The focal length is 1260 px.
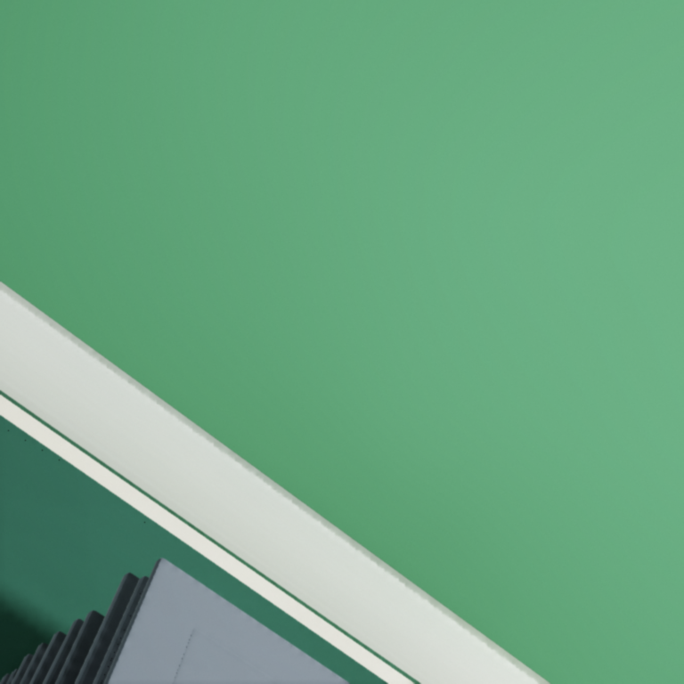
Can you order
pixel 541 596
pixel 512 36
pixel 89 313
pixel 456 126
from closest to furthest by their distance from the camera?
pixel 512 36, pixel 456 126, pixel 89 313, pixel 541 596

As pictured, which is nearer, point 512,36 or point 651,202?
point 512,36

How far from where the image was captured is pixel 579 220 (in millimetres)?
479

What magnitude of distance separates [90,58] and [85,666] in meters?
0.23

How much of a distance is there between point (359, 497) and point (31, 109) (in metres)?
0.24

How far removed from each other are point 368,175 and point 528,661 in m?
0.30

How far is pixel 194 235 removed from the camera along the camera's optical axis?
53.0 centimetres

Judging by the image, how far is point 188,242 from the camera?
0.53m

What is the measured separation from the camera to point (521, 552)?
60.8cm

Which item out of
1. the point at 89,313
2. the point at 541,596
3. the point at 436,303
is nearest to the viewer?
the point at 436,303

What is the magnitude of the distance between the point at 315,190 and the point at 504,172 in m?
0.08

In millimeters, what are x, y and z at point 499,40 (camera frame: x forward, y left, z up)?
(440, -55, 105)

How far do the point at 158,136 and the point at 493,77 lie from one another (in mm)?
138

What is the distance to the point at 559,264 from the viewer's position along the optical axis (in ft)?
1.62

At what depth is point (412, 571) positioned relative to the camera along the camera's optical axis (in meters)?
0.64

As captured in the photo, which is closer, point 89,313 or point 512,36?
point 512,36

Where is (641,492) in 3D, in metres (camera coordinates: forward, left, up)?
(0.563, -0.134, -0.068)

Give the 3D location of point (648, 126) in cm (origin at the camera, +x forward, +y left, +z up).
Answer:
(44.7, -10.9, 7.6)

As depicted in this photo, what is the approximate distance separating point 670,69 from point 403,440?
22.0 cm

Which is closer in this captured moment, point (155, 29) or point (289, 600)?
point (155, 29)

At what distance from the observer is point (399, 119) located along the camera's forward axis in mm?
470

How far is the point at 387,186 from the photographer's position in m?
0.49

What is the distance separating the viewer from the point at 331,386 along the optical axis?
568 millimetres
